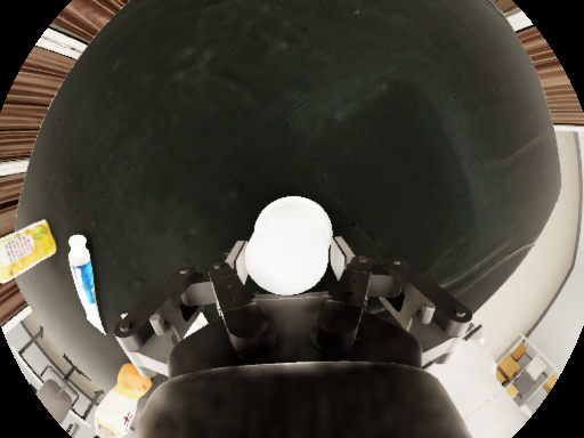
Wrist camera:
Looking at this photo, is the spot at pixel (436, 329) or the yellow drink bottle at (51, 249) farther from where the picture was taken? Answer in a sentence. Between the spot at pixel (436, 329) and the yellow drink bottle at (51, 249), the more distant from the lens is the yellow drink bottle at (51, 249).
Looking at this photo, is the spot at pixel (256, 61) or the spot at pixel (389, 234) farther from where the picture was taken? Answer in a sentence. Between the spot at pixel (256, 61) and the spot at pixel (389, 234), the more distant from the lens is the spot at pixel (389, 234).
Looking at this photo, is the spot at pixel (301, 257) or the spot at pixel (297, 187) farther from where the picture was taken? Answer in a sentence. Between the spot at pixel (301, 257) and the spot at pixel (297, 187), the more distant from the lens is the spot at pixel (297, 187).
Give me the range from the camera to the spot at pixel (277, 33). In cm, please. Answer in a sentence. The distance from the camera to the spot at pixel (277, 33) is 15.1 centimeters.
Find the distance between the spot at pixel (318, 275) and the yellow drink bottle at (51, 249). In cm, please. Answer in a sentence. From the spot at pixel (318, 275) to the yellow drink bottle at (51, 249) it is 41.3 centimeters.
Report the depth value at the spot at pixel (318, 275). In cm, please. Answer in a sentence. The z-distance from the camera to the spot at pixel (318, 275) is 14.3 centimeters.
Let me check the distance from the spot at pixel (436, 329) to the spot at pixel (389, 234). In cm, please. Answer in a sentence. Measured point to point, the spot at pixel (436, 329) and the spot at pixel (389, 234) are 15.5 centimeters apart.
